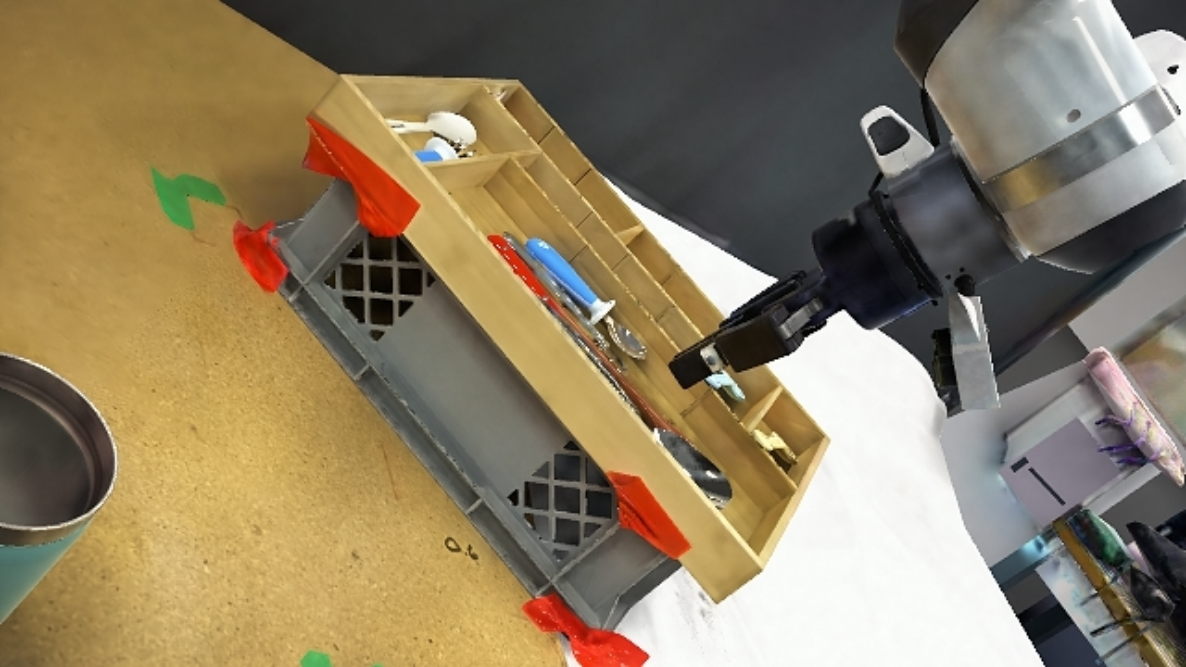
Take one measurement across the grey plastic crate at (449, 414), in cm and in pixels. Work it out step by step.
Real span ≈ 37.4 cm
Edges: (301, 216), (629, 608)
Span in the image = √((629 - 301)² + (608 - 216)²) = 511 px
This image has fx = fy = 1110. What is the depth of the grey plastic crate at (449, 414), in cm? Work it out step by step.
Depth = focal length · real span / span in the image = 1110 · 37.4 / 511 = 81.2 cm
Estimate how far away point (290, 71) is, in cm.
108.3
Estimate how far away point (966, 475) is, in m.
2.458
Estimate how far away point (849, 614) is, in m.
1.142
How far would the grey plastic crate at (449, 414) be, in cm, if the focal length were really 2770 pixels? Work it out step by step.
Depth = focal length · real span / span in the image = 2770 · 37.4 / 511 = 202.7 cm
